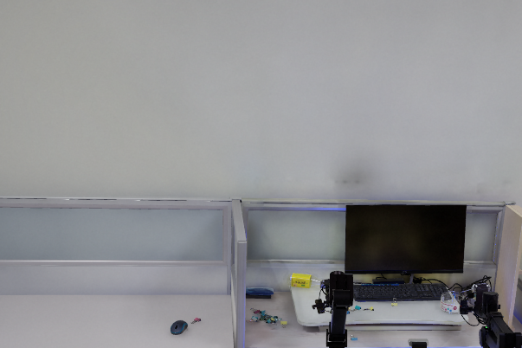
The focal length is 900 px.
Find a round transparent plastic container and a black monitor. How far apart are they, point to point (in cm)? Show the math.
Round transparent plastic container: at (454, 302), depth ≈ 386.0 cm
Black monitor: at (400, 228), depth ≈ 404.8 cm
Difference in the image plane ≈ 38.9 cm
Depth difference = 404.8 - 386.0 = 18.8 cm
Distance = √(difference in the image plane² + depth difference²) = √(38.9² + 18.8²) = 43.2 cm
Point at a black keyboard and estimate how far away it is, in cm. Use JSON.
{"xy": [392, 291], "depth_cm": 403.7}
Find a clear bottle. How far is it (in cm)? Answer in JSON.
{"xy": [295, 279], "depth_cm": 408.3}
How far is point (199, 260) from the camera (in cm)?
409.5
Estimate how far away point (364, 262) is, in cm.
407.7
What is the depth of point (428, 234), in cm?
406.6
